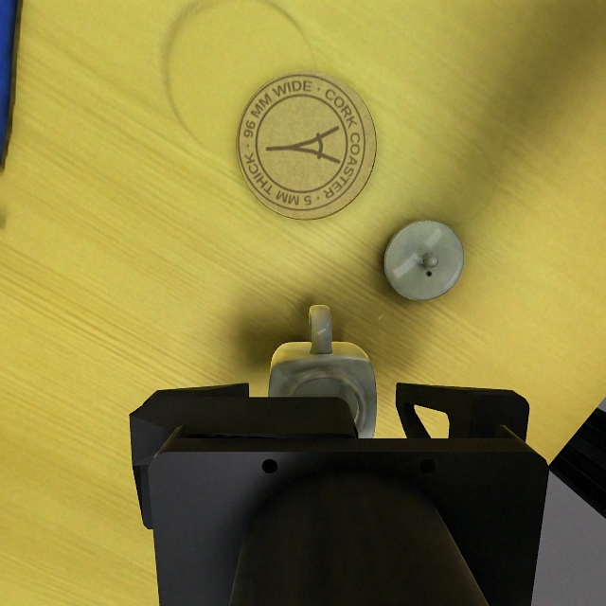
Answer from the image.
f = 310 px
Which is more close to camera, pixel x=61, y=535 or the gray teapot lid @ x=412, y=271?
the gray teapot lid @ x=412, y=271

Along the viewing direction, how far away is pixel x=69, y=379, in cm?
23.4 cm

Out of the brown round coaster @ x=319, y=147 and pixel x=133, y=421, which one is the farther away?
the brown round coaster @ x=319, y=147

